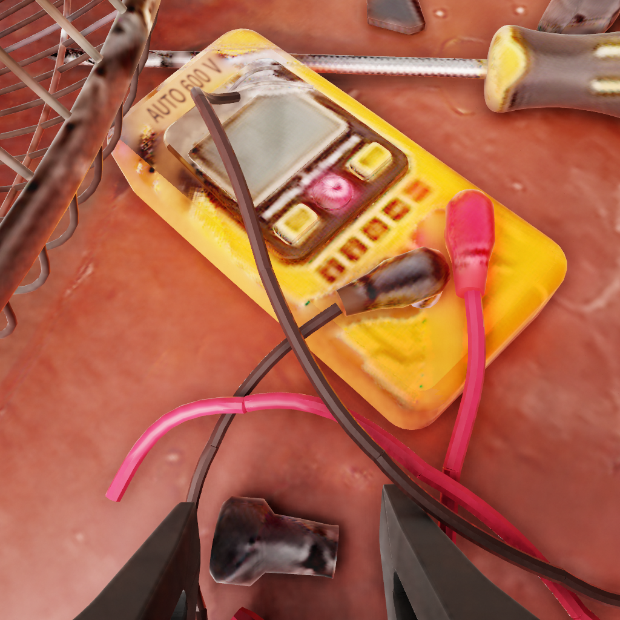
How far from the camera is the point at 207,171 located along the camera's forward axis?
0.136m

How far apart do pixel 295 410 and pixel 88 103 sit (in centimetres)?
7.8

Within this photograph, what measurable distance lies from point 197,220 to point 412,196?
0.160 feet

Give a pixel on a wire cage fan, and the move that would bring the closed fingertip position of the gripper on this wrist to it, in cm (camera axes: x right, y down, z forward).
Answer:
[60, 166], offset (-3.5, -6.1, -2.0)

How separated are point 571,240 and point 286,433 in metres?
0.087

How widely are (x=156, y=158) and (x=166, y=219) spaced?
0.061 ft

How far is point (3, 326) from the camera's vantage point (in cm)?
15.3

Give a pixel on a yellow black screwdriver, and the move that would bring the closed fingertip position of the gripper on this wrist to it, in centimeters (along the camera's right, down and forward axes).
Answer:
(569, 78), offset (7.0, -9.8, 3.9)

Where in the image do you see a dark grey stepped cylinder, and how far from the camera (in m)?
[238,545], 0.112 m

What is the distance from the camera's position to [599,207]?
0.153 meters

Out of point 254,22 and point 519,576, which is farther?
point 254,22

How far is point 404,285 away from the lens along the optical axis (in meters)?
0.109

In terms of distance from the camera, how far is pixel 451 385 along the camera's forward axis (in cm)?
11.5

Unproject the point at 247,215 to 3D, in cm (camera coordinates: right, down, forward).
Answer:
(-1.1, -1.6, 10.1)

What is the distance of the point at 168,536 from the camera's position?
93 mm

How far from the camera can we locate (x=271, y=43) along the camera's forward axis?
15.5 centimetres

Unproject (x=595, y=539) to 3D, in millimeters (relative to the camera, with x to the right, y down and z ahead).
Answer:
(59, 48, 122)

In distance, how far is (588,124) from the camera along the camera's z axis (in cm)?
16.4

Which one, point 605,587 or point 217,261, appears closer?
point 605,587

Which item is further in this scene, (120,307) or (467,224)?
(120,307)
